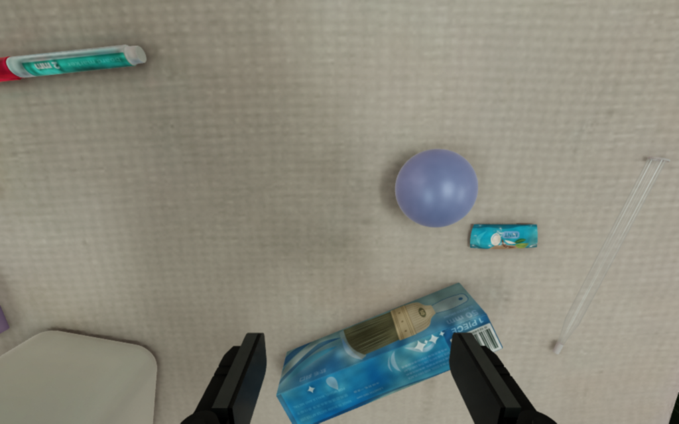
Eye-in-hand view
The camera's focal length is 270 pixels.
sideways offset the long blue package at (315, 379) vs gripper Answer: Left: 3.0 centimetres
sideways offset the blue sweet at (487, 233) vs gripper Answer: Right: 13.2 centimetres
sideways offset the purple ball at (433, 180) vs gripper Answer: Right: 5.9 centimetres
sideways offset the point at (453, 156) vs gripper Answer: Right: 7.6 centimetres
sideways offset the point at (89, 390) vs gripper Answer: Left: 22.2 centimetres
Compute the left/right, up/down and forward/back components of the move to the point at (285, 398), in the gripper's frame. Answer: Left: 5.8 centimetres, down: 13.7 centimetres and forward: 8.4 centimetres
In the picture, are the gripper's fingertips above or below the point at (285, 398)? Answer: Above
